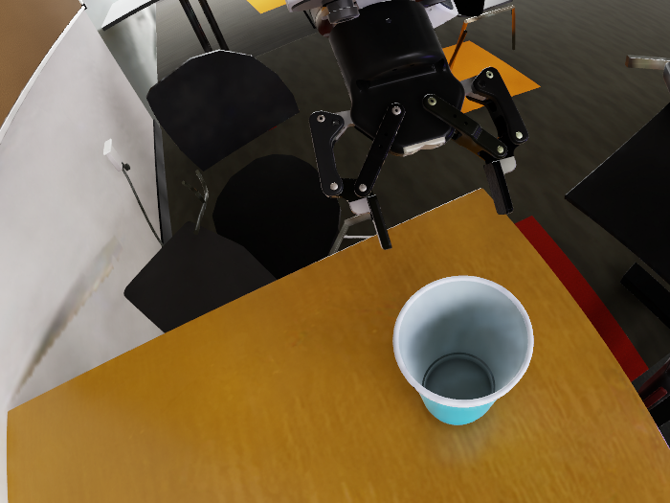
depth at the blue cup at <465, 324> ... 34.0 cm
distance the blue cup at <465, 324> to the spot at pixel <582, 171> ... 142.3 cm
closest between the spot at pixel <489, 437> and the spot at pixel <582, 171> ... The spot at pixel <489, 437>
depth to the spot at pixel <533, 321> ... 39.1 cm
